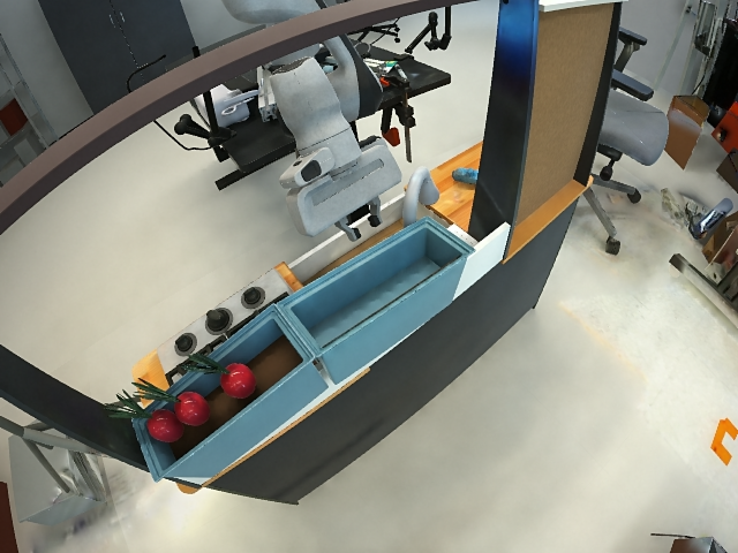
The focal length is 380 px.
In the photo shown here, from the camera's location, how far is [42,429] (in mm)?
612

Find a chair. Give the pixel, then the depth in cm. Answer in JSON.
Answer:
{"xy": [638, 125], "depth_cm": 105.9}

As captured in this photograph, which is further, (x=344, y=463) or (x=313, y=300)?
(x=344, y=463)

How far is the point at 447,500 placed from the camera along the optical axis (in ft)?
3.062

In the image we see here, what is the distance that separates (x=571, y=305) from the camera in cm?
125.1

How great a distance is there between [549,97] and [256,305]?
635mm

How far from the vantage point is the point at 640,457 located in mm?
885

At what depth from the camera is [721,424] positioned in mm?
857

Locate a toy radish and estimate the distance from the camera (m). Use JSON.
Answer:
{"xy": [234, 373], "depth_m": 0.421}

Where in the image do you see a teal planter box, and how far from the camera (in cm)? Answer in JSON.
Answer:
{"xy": [401, 279], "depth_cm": 57.0}

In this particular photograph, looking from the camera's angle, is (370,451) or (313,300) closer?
(313,300)

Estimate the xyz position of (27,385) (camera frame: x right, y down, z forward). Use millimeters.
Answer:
(-337, 107, 251)

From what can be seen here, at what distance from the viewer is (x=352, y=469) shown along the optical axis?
1.024m

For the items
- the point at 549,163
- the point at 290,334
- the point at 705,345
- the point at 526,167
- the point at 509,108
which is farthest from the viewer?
the point at 705,345

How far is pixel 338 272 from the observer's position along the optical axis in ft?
1.657

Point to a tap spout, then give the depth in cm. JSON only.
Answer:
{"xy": [414, 194], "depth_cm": 53.4}

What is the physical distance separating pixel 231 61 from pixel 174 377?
58.3cm

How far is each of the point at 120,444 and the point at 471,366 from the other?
1.037 metres

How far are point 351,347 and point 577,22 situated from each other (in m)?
0.603

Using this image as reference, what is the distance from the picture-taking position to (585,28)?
45.8 centimetres

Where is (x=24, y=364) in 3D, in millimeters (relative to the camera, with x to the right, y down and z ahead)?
(-353, 91, 265)
